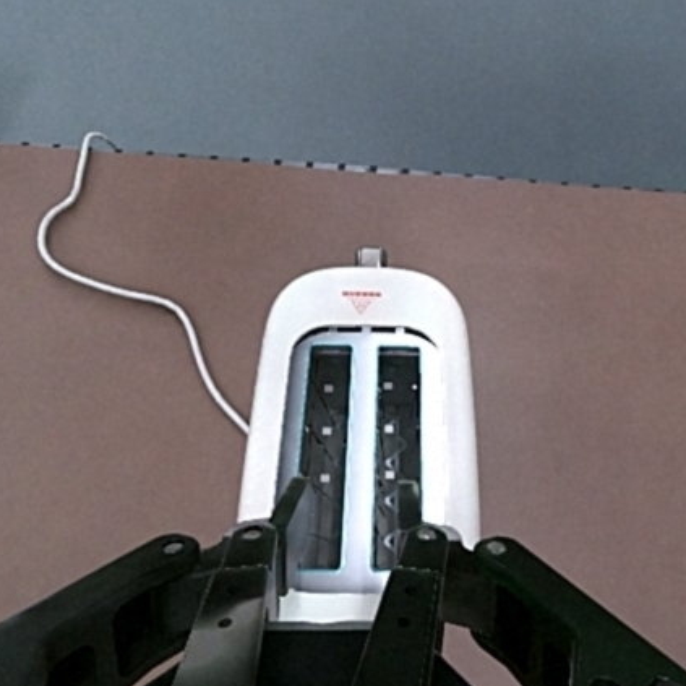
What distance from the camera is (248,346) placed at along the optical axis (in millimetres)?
451

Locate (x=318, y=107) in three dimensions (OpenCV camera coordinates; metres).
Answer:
(-0.053, -0.882, 1.840)

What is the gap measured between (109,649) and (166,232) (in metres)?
0.502

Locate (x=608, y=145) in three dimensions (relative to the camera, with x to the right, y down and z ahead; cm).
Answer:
(105.5, -74.0, 161.0)

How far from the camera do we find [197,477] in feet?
1.273

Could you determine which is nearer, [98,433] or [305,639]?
[305,639]

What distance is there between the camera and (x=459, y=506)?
0.669ft

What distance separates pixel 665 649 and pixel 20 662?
1.360 feet

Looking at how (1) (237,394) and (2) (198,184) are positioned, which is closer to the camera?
(1) (237,394)

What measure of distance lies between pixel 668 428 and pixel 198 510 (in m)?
0.443

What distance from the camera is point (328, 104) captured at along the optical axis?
184.6 cm

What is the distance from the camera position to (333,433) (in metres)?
0.353

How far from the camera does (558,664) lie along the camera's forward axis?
0.078 meters

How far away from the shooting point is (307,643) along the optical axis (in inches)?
2.99

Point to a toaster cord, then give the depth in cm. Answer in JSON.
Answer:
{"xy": [195, 343], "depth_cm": 45.2}

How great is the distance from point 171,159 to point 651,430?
0.630 m

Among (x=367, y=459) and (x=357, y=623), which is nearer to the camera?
(x=357, y=623)

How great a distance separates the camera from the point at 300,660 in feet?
0.233
